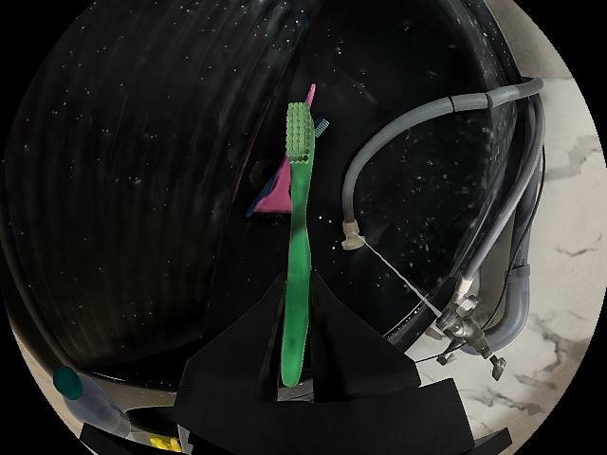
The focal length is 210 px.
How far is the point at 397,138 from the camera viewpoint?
271mm

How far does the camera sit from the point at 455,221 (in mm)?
250

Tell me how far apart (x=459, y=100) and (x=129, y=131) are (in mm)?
286

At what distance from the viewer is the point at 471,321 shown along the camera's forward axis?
0.544 feet

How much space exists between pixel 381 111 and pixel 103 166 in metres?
0.314

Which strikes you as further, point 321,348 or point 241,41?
point 241,41

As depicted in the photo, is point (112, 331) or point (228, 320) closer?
point (112, 331)

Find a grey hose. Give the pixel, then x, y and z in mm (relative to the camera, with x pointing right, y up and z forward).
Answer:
(357,243), at (89, -26, 344)

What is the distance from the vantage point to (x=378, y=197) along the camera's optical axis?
32.9 centimetres

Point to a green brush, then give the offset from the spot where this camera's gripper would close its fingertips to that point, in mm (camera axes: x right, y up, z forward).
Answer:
[299,284], offset (1, -1, -6)

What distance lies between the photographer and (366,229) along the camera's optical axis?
13.75 inches

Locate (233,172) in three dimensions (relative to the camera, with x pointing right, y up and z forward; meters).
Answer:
(-0.066, 0.052, 0.190)

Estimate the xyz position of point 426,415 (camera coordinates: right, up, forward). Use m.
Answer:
(0.028, -0.042, 0.029)

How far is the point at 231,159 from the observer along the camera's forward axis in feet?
0.589

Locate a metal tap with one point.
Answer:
(475, 339)

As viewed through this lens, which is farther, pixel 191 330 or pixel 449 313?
pixel 191 330

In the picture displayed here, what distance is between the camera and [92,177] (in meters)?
0.096

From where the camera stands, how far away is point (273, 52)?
142mm

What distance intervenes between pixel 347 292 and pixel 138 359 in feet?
1.129

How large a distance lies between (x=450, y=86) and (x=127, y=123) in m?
0.305
